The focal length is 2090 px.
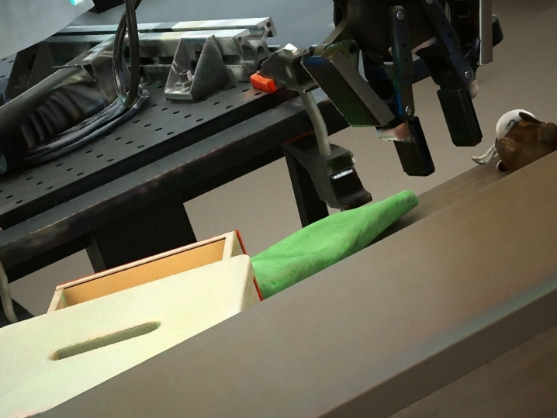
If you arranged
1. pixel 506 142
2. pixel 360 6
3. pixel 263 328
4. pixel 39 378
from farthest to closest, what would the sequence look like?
1. pixel 506 142
2. pixel 360 6
3. pixel 39 378
4. pixel 263 328

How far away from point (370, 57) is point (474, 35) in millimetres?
74

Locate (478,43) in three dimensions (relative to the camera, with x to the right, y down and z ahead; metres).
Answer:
(0.123, -0.102, 1.283)

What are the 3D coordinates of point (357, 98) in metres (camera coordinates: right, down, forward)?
(0.046, -0.065, 1.228)

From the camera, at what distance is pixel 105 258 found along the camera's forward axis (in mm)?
1587

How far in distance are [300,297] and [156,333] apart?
105 millimetres

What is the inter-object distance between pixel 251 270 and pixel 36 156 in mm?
522

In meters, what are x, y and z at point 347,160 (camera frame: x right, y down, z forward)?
(0.051, -0.036, 1.536)

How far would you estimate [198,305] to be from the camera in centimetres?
107.1

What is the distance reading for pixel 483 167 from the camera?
1495 millimetres

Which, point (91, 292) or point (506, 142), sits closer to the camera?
point (91, 292)

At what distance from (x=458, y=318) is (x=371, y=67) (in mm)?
394

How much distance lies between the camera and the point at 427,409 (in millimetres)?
1134

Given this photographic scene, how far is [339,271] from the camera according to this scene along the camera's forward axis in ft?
3.26

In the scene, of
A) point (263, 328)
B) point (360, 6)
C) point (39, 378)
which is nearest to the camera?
point (263, 328)

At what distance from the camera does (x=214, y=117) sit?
1.57 metres

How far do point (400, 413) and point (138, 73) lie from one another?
240 millimetres

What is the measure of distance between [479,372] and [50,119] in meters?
0.57

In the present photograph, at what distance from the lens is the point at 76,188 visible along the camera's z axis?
1.53 meters

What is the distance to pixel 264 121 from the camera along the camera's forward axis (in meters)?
1.56

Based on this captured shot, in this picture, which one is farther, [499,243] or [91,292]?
[91,292]

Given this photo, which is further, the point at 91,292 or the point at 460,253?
the point at 91,292

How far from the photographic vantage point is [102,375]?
3.342 feet
